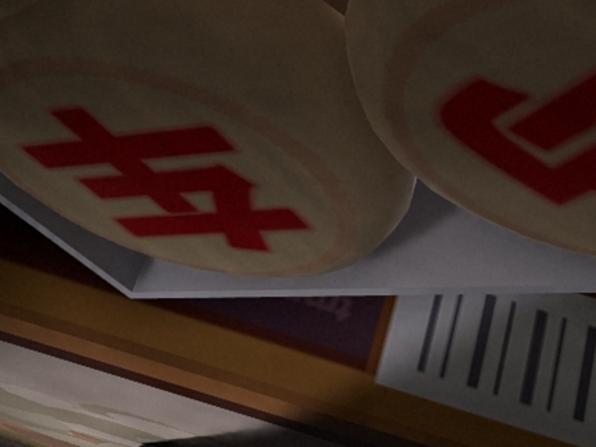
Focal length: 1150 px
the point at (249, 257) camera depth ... 2.7 in
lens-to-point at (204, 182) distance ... 2.4 in
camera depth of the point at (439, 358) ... 3.7 in
